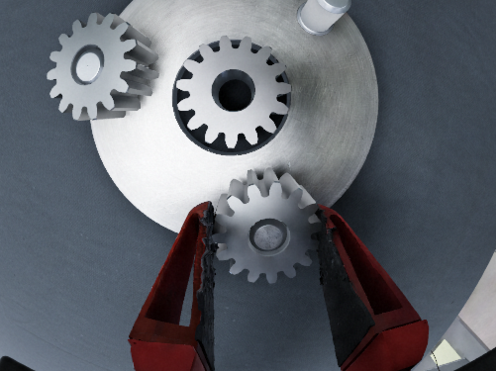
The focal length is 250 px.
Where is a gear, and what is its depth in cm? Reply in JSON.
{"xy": [288, 201], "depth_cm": 8.7}
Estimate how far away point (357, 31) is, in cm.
9.5
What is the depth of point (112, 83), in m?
0.08
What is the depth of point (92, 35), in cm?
7.1
